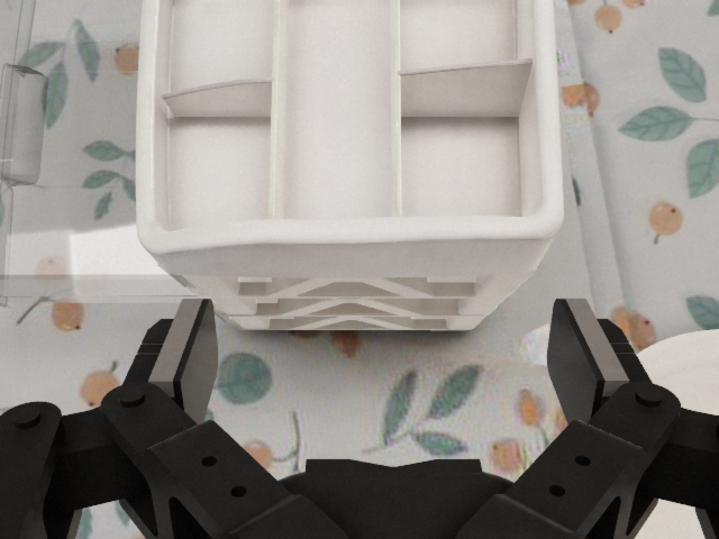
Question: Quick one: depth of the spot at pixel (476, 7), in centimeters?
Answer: 33cm

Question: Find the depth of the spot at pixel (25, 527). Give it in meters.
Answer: 0.12m

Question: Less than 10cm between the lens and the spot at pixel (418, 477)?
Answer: nope

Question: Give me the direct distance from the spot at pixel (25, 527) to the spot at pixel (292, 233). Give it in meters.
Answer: 0.16m

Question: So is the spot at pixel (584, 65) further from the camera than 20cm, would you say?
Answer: yep

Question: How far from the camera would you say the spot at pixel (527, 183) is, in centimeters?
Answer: 29cm

